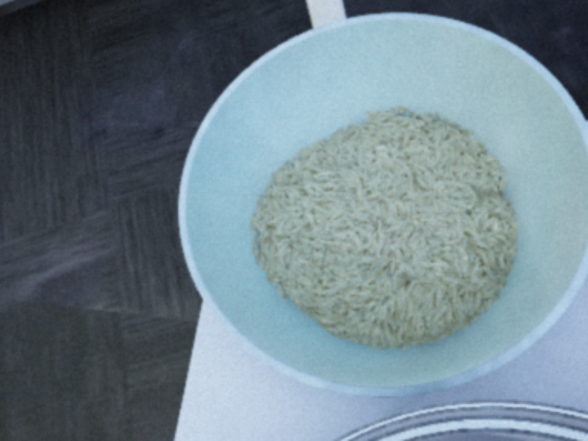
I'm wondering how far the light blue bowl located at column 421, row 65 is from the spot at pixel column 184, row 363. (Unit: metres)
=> 0.783
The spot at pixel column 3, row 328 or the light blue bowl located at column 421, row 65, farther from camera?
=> spot at pixel column 3, row 328
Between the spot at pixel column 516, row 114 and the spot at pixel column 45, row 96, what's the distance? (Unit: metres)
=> 1.189
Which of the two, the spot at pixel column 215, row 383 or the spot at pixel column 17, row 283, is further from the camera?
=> spot at pixel column 17, row 283
